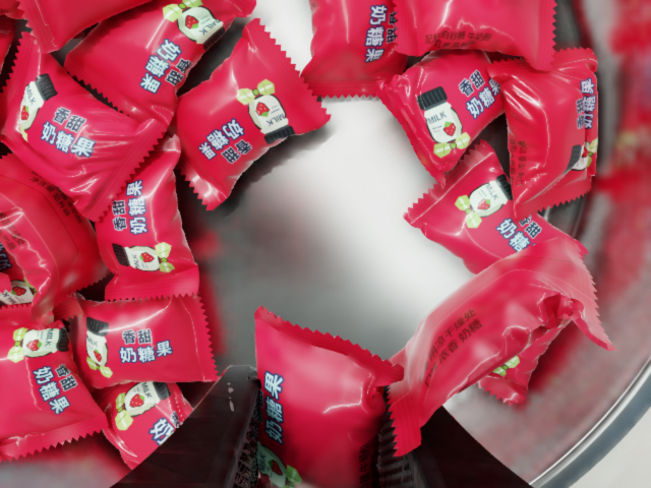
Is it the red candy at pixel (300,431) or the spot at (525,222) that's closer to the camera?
The red candy at pixel (300,431).
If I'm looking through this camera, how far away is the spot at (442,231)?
Around 16.5 centimeters.
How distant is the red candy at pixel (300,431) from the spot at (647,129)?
Around 11.7 centimeters.
